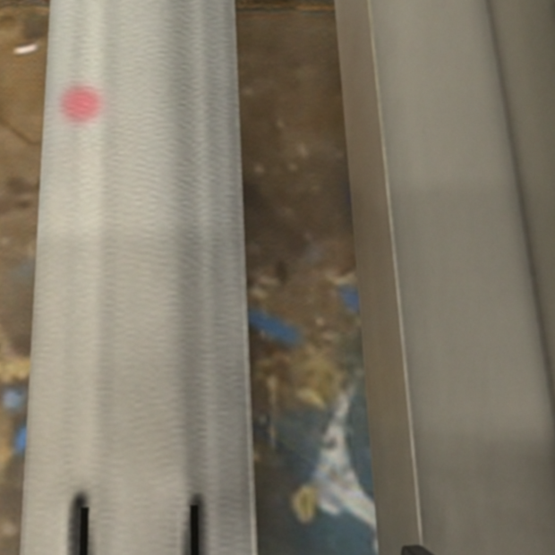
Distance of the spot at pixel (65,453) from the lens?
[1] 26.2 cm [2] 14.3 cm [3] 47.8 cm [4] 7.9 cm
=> 2
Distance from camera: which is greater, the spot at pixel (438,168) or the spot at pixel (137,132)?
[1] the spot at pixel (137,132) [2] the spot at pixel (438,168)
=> 2
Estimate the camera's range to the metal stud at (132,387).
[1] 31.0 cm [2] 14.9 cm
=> 2
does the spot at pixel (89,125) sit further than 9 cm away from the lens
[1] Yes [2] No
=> 1
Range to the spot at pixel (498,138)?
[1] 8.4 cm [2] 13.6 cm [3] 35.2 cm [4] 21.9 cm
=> 4
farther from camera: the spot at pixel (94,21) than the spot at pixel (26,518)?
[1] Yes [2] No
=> 1
